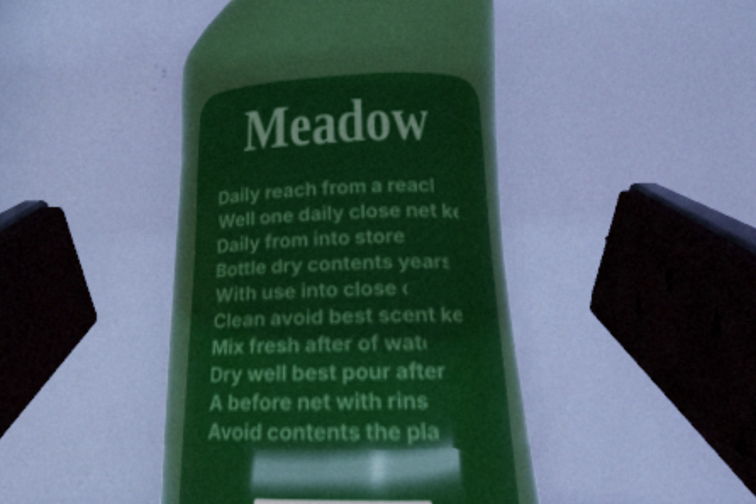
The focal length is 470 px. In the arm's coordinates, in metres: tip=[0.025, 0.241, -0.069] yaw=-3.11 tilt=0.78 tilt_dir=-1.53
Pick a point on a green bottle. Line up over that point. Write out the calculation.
Green bottle: at (370, 43)
Where the gripper would land: (338, 287)
Gap right in the image ≈ 0.009 m
Gap up in the image ≈ 0.055 m
Image right, in the arm's axes = (cos(yaw), sin(yaw)) = (cos(-3.11), sin(-3.11)) = (-1.000, -0.032)
Image up, in the arm's axes = (-sin(yaw), cos(yaw)) = (0.032, -1.000)
Move = gap right · image right + gap up · image up = 0.009 · (-1.000, -0.032) + 0.055 · (0.032, -1.000) = (-0.007, -0.055) m
New position = tip + move = (0.025, 0.241) + (-0.007, -0.055) = (0.018, 0.186) m
Distance to move = √((-0.007)² + (-0.055)²) = 0.055 m
Lined up before the move (within 0.02 m)? 0.055 ≥ 0.02, so no
